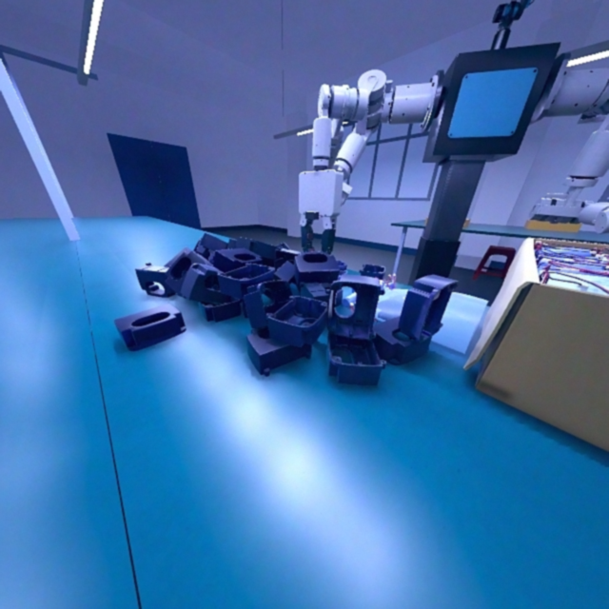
the dark blue housing @ (418, 323) camera depth: 248 mm
3D dist the point at (233, 488) to the dark blue housing @ (418, 323): 240 mm
estimated 3D distance, the point at (340, 510) to the point at (144, 240): 1282 mm
the point at (492, 508) depth: 146 mm
the point at (162, 450) distance from lens: 173 mm
nearer of the point at (340, 510) and the point at (144, 240): the point at (340, 510)
